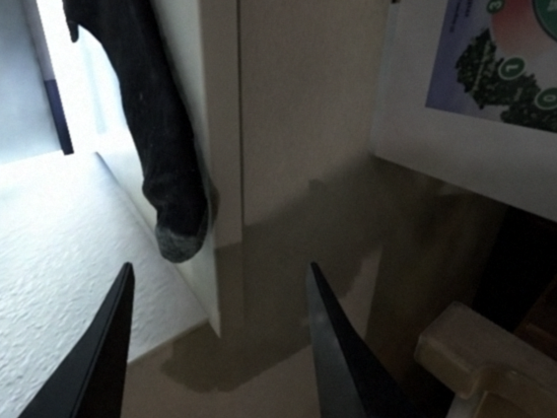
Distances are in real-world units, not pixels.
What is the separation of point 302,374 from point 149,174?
1.051ft

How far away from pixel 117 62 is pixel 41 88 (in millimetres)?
302

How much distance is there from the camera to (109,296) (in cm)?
11.1

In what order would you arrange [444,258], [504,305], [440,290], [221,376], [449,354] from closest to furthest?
[449,354] → [221,376] → [444,258] → [440,290] → [504,305]

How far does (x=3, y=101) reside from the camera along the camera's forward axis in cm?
33.5

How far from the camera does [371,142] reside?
0.923 feet

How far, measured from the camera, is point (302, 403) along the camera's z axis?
43.7cm

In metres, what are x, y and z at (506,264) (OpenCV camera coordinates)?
(0.496, 0.097, 0.878)

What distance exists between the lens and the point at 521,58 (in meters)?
0.189

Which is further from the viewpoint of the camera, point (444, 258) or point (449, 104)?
point (444, 258)

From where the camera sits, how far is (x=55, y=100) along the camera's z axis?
0.372 meters

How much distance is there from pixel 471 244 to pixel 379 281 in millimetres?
299

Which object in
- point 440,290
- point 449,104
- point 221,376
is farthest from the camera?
point 440,290

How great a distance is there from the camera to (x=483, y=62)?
0.658ft

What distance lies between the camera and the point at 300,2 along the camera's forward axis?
0.546 feet

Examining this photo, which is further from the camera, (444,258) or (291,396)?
(444,258)

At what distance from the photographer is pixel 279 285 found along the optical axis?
0.948 feet

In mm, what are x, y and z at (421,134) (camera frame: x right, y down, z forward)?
(100, -61, 248)

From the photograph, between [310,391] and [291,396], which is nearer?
[291,396]

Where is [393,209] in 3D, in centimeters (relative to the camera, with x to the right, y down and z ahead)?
(11.5, -1.0, 37.4)

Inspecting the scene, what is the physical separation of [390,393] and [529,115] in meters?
0.178

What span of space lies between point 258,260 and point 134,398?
0.413ft

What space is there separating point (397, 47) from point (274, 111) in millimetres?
112
